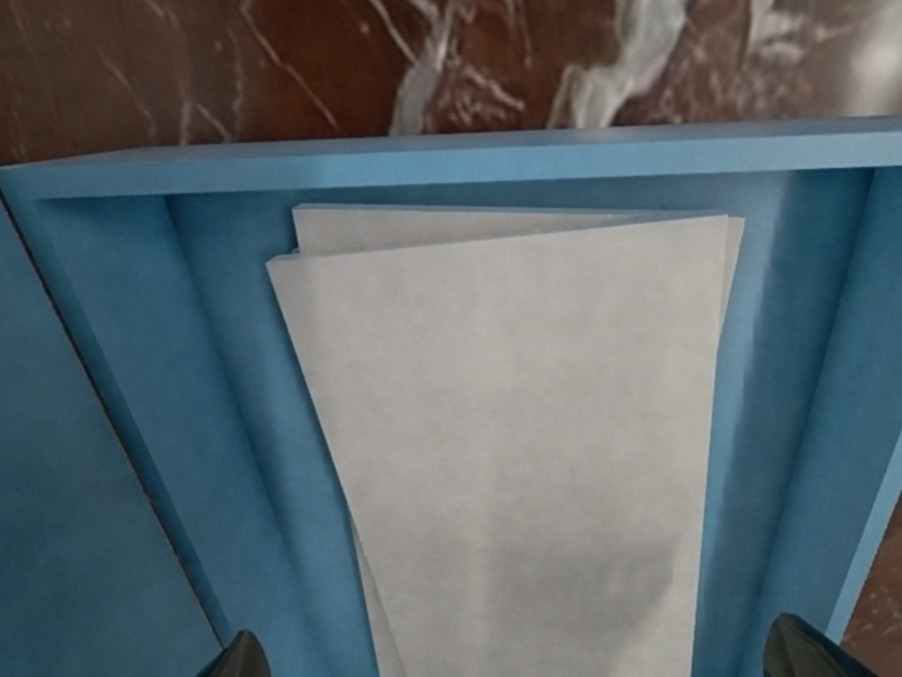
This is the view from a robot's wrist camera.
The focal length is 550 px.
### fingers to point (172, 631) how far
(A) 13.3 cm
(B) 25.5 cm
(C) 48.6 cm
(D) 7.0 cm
(D)

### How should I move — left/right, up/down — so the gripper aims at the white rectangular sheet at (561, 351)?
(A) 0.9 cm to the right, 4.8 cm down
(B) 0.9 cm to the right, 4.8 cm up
(B)

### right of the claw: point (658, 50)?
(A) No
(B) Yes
(B)

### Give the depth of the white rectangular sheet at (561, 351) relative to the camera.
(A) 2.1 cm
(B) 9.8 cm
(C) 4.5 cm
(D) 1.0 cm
(B)

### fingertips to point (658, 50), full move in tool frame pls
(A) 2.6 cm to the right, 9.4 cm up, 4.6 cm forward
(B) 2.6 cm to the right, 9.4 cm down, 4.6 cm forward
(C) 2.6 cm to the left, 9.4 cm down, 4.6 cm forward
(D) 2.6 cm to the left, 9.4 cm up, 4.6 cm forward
(A)

